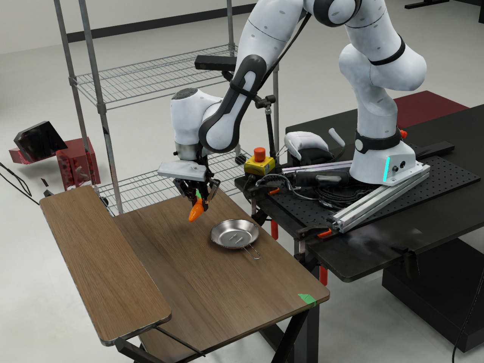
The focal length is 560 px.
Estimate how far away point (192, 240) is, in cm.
156.3
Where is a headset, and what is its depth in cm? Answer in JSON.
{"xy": [309, 144], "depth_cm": 182.9}
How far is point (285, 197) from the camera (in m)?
1.696
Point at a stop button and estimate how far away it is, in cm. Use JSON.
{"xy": [255, 164], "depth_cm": 178.7}
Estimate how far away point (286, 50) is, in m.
1.300
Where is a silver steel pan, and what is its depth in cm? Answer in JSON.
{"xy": [241, 225], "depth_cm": 159.7}
